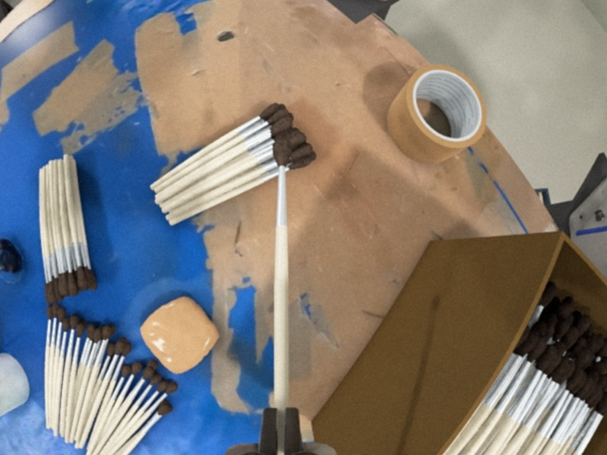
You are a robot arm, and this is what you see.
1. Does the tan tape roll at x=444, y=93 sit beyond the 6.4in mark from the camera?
Yes
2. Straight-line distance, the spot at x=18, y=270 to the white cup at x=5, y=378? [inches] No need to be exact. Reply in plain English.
Just about 6in.
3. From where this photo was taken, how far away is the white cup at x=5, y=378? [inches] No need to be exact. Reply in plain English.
Looks like 12in.
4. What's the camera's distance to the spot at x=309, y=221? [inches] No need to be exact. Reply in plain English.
It's about 15in away.
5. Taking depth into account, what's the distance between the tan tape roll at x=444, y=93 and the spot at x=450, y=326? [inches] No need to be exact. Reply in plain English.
About 11in apart.
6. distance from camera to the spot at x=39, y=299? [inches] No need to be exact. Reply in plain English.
14in from the camera.
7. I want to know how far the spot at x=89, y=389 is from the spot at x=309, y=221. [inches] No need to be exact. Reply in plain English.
~14in
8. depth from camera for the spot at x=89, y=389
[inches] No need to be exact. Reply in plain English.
Estimated at 13in.
